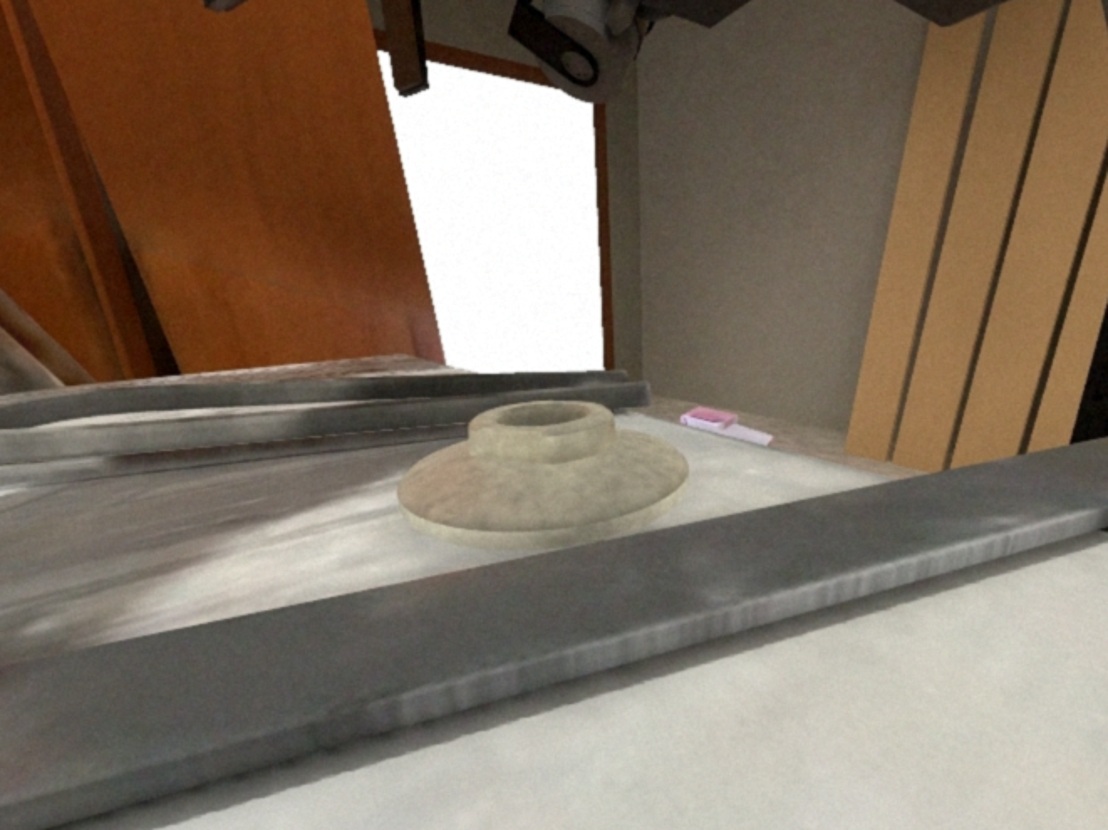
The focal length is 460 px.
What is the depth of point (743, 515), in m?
0.062
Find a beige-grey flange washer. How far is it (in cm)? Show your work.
Pixel: (522, 455)
Opposite edges: (403, 475), (688, 475)
Size in the image = 688 - 403 = 285 px
True size ~ 4.9 cm
Distance from the camera = focal length * true size / size in the image = 460 * 4.9 / 285 = 7.9 cm
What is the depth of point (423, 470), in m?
0.080
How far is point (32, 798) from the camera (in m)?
0.030
